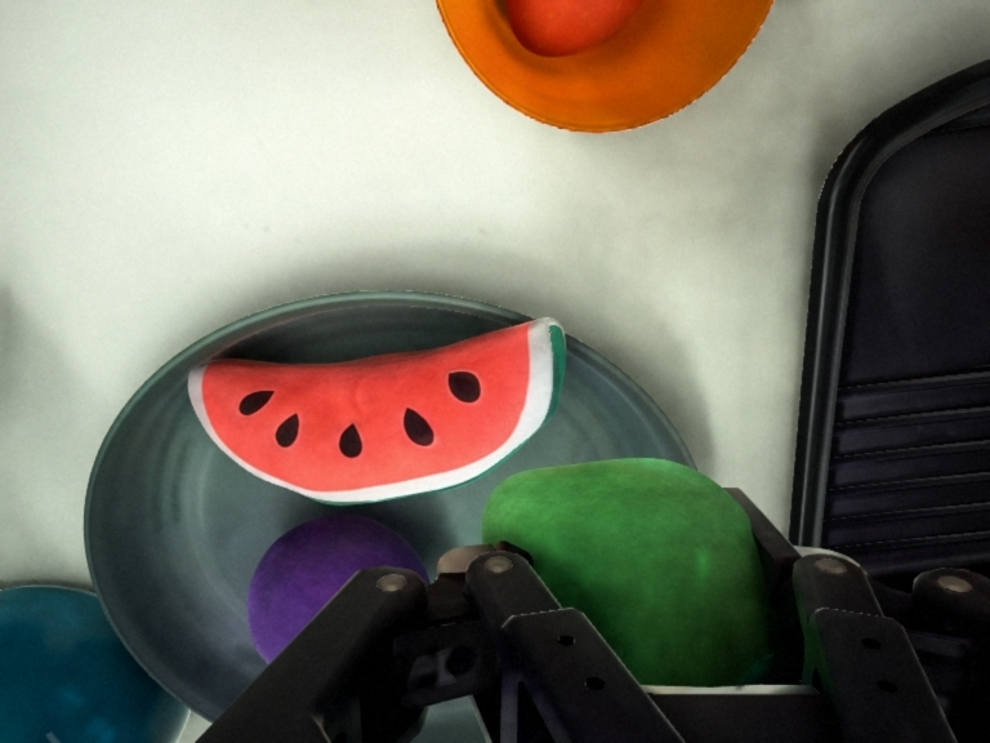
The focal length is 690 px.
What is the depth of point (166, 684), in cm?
30.3
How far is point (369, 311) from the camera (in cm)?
25.4
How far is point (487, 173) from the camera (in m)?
0.244
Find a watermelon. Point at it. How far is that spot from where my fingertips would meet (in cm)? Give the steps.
Where the fingertips would meet: at (614, 519), depth ≈ 17.0 cm
Watermelon: at (285, 416), depth ≈ 23.7 cm
Ahead = object depth − fingertip depth = 23.7 − 17.0 = 6.7 cm
Right of the fingertips ≈ -10.2 cm
Down from the fingertips ≈ -2.1 cm
Straight-line distance = √(ahead² + right² + down²) = √(6.7² + (-10.2)² + (-2.1)²) = 12.4 cm
